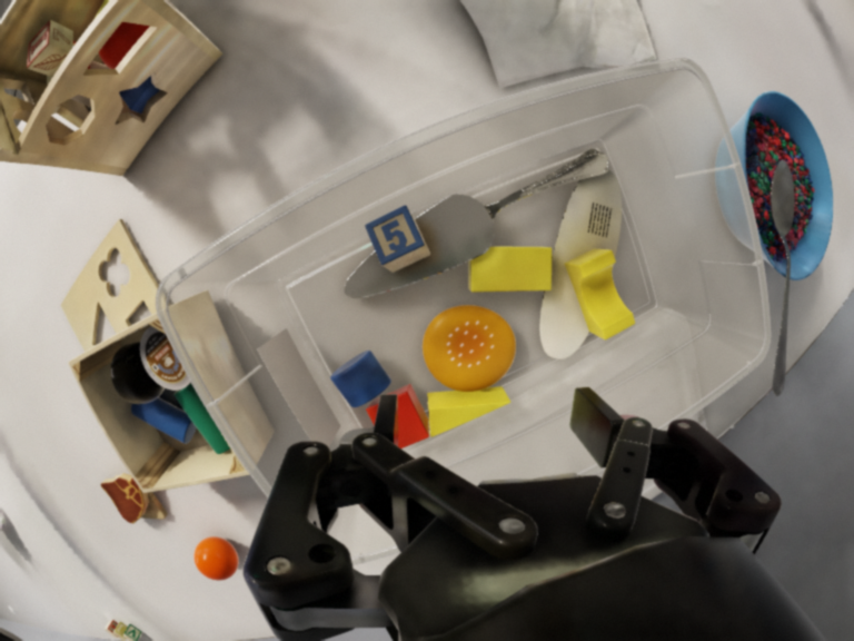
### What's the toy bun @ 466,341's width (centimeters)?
6.9 cm

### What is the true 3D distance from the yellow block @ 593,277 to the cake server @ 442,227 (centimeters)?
11.5 cm

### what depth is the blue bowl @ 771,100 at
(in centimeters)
19.1 cm

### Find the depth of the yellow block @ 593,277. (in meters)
0.251 m

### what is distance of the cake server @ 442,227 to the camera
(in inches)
10.0 in

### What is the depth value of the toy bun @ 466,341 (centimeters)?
26.4 cm

